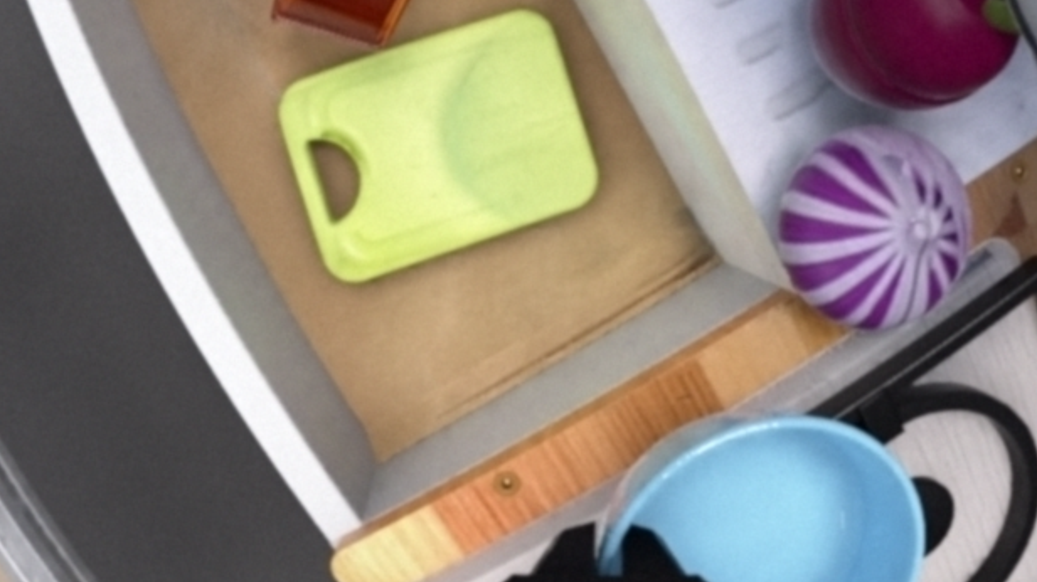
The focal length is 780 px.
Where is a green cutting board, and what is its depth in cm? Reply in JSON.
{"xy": [478, 132], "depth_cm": 28.4}
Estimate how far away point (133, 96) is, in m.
0.22
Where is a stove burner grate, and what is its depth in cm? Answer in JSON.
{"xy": [866, 402], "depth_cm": 21.9}
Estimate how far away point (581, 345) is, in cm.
29.1
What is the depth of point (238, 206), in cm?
27.4
